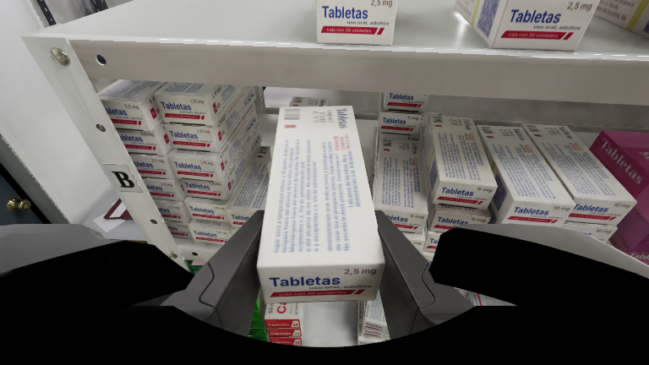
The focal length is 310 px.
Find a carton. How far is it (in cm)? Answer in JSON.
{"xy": [304, 215], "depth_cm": 11.7}
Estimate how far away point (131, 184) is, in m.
0.263
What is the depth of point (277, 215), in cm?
11.6
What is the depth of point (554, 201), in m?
0.220
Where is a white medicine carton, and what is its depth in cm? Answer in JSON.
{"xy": [144, 141], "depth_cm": 25.5}
